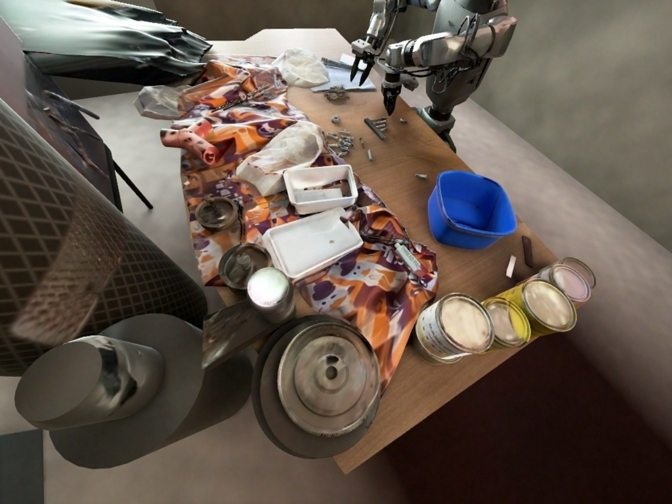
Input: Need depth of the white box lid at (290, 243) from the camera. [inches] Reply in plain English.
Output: The distance between the lens and the white box lid at (290, 243) is 23.2 inches.
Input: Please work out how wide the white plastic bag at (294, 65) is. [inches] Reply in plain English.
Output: Side to side, the width of the white plastic bag at (294, 65) is about 8.0 inches.
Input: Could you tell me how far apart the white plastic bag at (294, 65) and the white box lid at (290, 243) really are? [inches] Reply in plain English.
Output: Measured in 3D, the distance from the white plastic bag at (294, 65) to the white box lid at (290, 243) is 33.2 inches.
